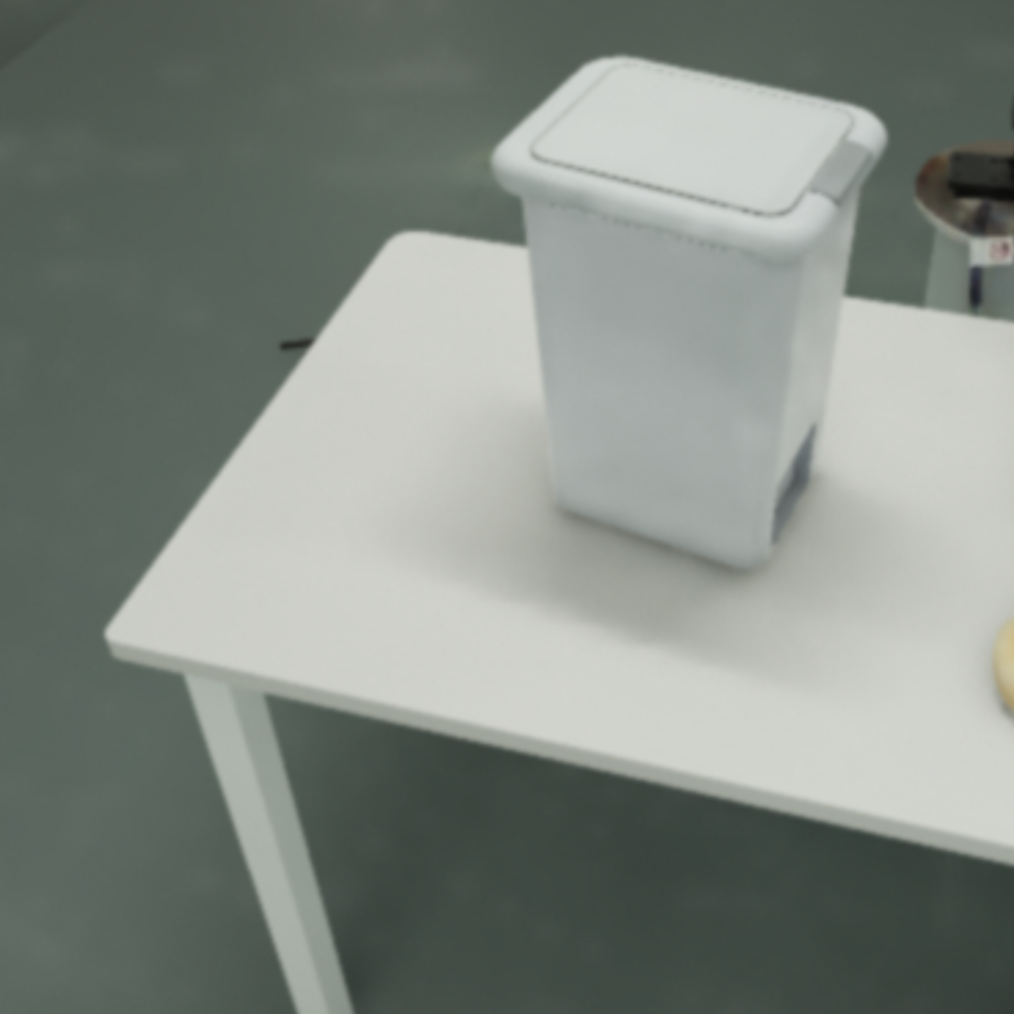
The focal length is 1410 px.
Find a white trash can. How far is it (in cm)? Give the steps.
Pixel: (709, 456)
Edges: (609, 523), (705, 74)
Apparent size = √((705 - 609)² + (523 - 74)²) = 459 px
Physical size ≈ 37.0 cm
Depth = focal length · physical size / apparent size = 1410 · 37.0 / 459 = 113.7 cm
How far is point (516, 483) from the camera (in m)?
1.230
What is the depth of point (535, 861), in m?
1.800
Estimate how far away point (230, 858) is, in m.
1.806
